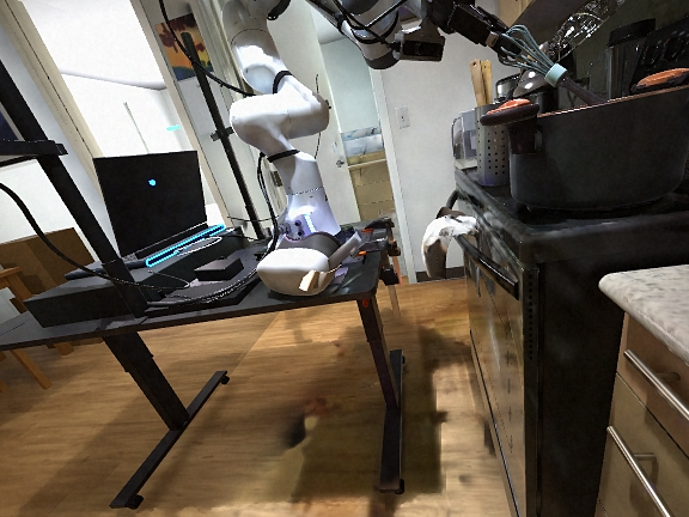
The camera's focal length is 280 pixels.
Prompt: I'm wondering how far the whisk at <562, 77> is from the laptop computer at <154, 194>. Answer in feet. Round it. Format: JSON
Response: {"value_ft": 3}

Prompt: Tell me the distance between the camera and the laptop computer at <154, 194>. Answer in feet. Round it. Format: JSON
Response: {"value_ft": 3}

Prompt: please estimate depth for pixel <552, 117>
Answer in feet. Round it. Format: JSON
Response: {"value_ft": 1}

